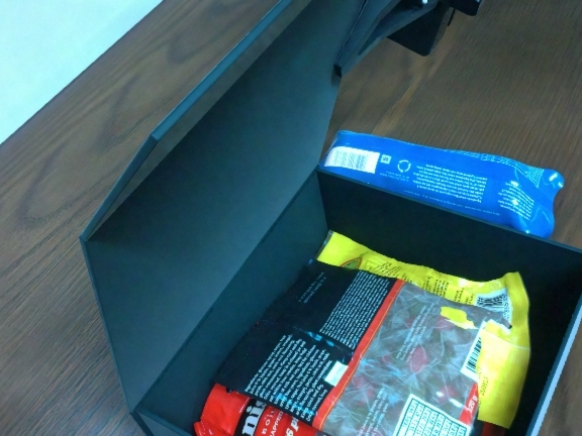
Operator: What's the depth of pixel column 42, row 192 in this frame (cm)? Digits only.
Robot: 59.3
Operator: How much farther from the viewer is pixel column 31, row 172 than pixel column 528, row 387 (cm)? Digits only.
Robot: 20.7
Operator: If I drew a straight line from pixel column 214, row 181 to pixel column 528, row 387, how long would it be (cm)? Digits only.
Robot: 24.8
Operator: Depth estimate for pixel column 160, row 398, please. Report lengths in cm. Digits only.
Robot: 36.5
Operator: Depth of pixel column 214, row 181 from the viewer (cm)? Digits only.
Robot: 27.5
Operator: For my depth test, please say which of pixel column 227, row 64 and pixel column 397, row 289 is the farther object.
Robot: pixel column 397, row 289
